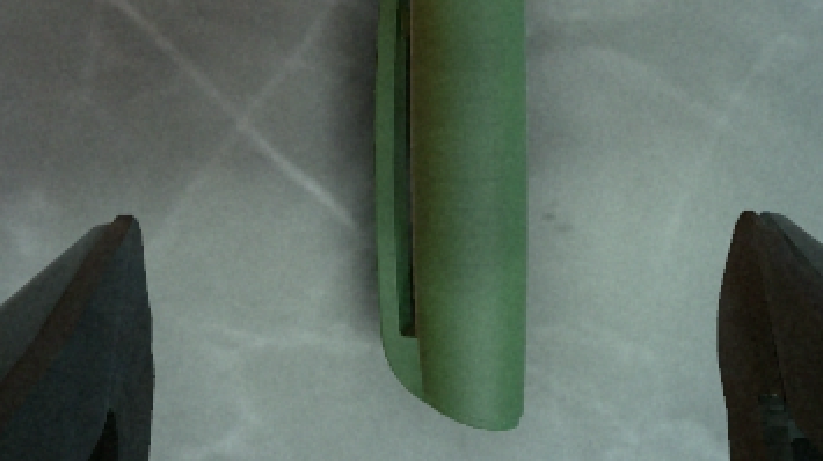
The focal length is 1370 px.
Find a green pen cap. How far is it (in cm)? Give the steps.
Location: (471, 75)
Edges: (375, 176), (527, 176)
Size in pixels = 527 - 375 = 152 px
Physical size: about 1.8 cm
Distance from the camera = focal length * physical size / size in pixels = 1370 * 1.8 / 152 = 16.2 cm
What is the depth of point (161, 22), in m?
0.167
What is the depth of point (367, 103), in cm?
16.8
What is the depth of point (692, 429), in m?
0.172
